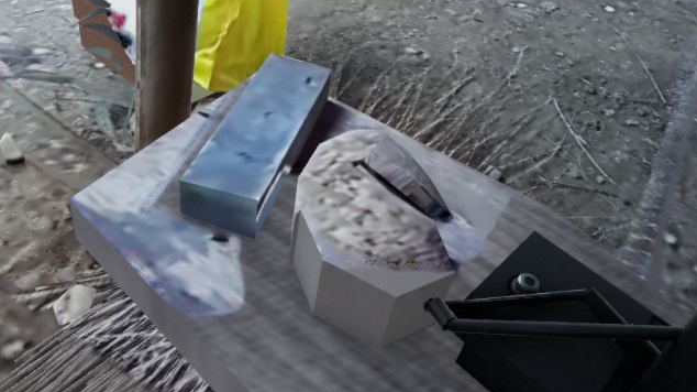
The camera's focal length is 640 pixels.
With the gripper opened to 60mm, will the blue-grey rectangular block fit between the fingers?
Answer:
Yes.
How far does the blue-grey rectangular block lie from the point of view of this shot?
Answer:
About 345mm.
